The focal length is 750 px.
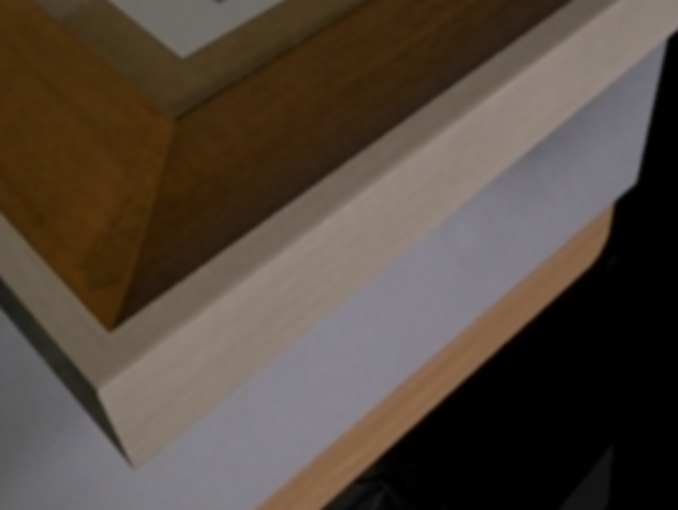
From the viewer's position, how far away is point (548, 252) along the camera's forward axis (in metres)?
0.601

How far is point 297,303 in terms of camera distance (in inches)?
2.91

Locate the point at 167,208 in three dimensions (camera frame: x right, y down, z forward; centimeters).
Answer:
(-1.7, -0.5, 7.4)

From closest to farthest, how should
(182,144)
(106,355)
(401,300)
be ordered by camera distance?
1. (106,355)
2. (182,144)
3. (401,300)

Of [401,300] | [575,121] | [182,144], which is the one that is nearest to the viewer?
[182,144]

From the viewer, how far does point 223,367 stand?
7.0cm

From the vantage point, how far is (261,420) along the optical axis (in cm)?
42.4

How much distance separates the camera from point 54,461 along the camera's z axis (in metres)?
0.323

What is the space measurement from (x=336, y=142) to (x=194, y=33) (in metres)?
0.035

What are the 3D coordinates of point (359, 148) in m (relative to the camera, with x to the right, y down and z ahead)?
(0.002, -0.010, 0.073)

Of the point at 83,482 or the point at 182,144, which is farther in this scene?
the point at 83,482

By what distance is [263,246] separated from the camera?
65 mm

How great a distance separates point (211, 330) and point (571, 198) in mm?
558

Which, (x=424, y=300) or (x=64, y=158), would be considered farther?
(x=424, y=300)

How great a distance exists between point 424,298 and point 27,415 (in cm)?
27.0

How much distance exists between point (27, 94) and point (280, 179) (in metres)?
0.033

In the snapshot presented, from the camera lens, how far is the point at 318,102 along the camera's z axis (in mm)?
85

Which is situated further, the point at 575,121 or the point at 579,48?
the point at 575,121

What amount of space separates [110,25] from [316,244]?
5.2 cm

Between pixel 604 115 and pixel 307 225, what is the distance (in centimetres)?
54.1

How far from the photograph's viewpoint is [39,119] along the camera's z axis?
3.16 inches

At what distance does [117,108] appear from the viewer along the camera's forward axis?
0.086 m

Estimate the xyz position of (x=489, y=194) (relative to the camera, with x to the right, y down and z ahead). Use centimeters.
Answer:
(9.7, -3.9, 49.4)
